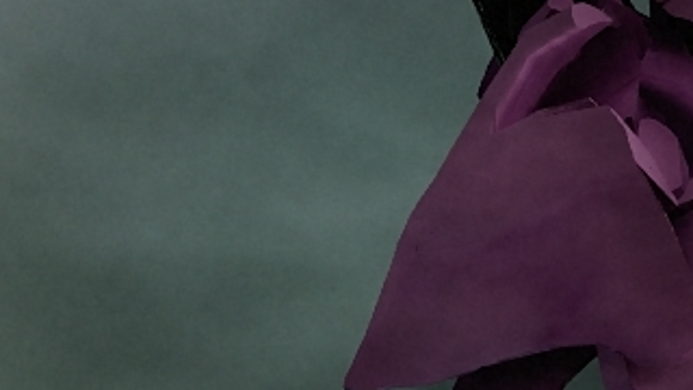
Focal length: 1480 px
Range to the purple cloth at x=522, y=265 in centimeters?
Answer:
22.5 cm from the camera.
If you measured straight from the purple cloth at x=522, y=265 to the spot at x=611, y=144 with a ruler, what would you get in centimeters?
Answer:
It's about 2.2 cm.
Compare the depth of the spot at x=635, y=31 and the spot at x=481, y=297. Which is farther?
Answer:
I think the spot at x=635, y=31.
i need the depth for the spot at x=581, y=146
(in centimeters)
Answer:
22.4 cm from the camera.
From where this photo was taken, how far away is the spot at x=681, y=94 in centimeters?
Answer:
Estimated at 26.2 cm.
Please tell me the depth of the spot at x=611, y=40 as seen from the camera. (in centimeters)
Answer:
Somewhere near 27.0 cm.
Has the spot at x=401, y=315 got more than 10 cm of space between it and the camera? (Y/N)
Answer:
Y
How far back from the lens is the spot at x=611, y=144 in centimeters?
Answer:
Depth: 22.2 cm.
